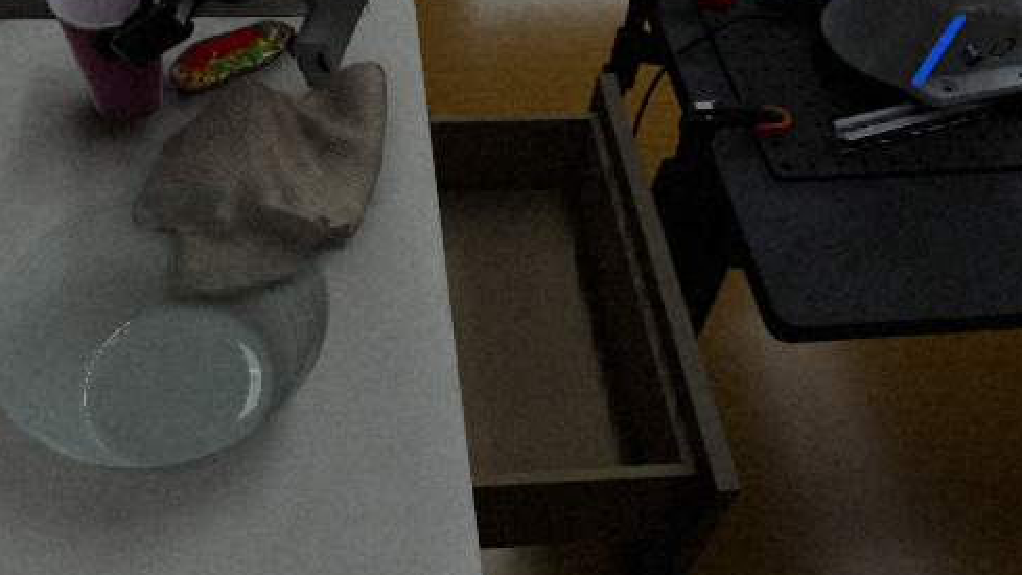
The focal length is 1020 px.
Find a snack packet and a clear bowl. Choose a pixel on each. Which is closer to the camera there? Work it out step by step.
Snack packet: at (262, 40), depth ≈ 92.3 cm
Clear bowl: at (184, 289), depth ≈ 73.4 cm
Depths: 73.4 < 92.3
Answer: clear bowl
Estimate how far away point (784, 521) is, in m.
1.566
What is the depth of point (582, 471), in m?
0.744
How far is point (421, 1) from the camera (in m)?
2.375
